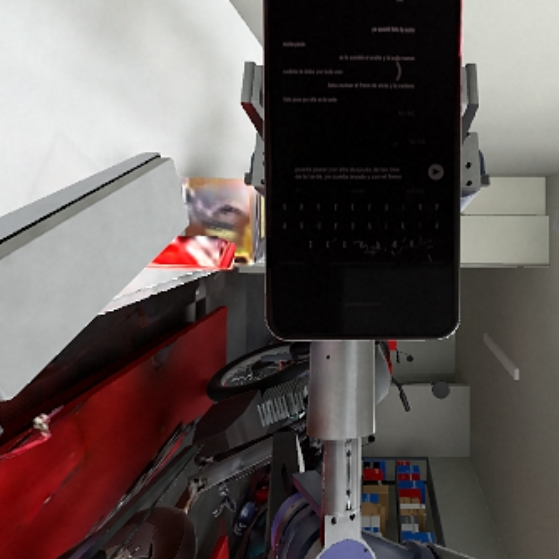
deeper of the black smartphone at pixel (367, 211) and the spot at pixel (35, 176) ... The spot at pixel (35, 176)
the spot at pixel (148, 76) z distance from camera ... 370 millimeters
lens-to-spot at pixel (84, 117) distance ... 312 millimeters
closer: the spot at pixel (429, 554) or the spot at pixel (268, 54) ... The spot at pixel (268, 54)
